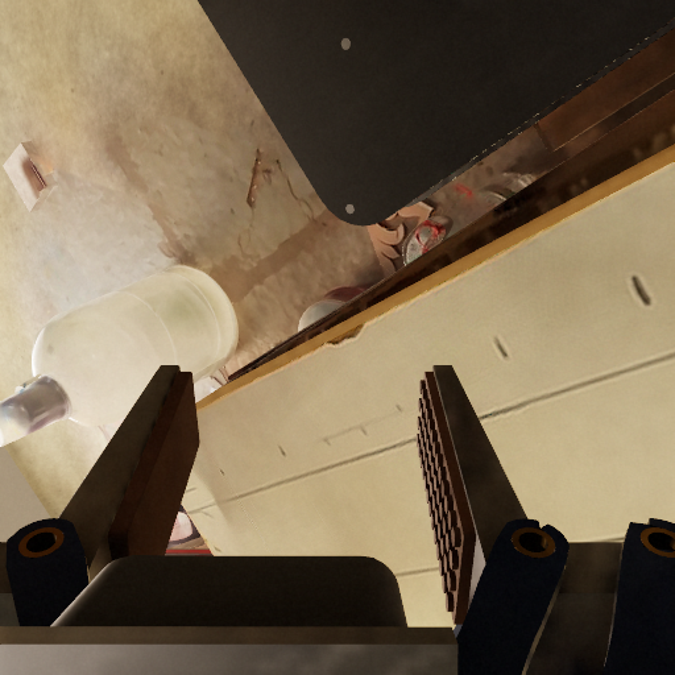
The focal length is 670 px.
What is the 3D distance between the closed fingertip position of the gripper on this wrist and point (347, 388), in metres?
0.09

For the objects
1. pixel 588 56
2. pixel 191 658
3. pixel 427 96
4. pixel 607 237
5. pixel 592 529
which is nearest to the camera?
pixel 191 658

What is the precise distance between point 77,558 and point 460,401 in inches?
3.08

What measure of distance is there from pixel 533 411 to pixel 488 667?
0.471 feet

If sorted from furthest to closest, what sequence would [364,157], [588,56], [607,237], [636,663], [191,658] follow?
1. [364,157]
2. [588,56]
3. [607,237]
4. [636,663]
5. [191,658]

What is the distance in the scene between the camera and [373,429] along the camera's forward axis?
25.4 cm

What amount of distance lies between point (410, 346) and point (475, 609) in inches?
5.83

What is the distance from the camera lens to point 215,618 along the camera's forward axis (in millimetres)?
42

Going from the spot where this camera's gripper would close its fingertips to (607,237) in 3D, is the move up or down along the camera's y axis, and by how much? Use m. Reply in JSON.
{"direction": "up", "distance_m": 0.042}

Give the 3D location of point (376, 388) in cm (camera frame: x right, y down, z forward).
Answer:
(1.4, 1.8, 24.5)

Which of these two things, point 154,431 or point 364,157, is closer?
point 154,431

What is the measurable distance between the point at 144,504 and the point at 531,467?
0.475 ft

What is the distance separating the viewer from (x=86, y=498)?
111 mm

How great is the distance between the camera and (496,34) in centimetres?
67.0

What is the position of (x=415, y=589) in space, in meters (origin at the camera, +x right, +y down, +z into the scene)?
(0.032, 0.103, 0.275)

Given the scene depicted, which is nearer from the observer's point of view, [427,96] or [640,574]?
[640,574]

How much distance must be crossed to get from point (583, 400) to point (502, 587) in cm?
12.6

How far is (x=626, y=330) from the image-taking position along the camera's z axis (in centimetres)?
18.7

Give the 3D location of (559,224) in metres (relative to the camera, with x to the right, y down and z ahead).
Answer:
(0.061, -0.031, 0.186)

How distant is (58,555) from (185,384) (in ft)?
0.19

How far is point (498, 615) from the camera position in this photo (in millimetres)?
84

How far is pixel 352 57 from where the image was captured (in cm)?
76.4

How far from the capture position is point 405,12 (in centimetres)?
71.1

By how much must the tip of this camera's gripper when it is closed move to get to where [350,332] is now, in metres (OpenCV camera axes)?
(0.012, -0.017, 0.082)

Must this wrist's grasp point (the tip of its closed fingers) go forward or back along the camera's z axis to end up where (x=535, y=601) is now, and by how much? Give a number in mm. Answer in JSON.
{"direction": "back", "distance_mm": 74}

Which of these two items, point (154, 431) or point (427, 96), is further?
point (427, 96)

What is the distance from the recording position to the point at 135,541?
109 mm
